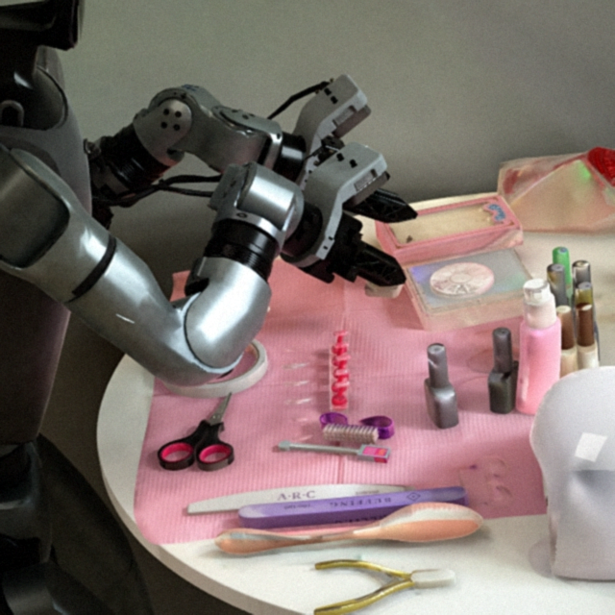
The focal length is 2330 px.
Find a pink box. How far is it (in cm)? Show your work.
Location: (485, 225)
Opposite edges: (380, 245), (516, 218)
Apparent size = √((516 − 380)² + (245 − 218)²) = 139 px
Physical size ≈ 13.0 cm
Distance from the camera = focal length × physical size ÷ apparent size = 2330 × 13.0 ÷ 139 = 217.9 cm
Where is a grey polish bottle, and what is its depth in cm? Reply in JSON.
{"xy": [507, 387], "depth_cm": 195.7}
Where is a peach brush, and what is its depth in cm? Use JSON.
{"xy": [445, 518], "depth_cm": 180.5}
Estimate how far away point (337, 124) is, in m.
2.12
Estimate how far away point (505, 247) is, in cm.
217.4
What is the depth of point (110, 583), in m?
2.20
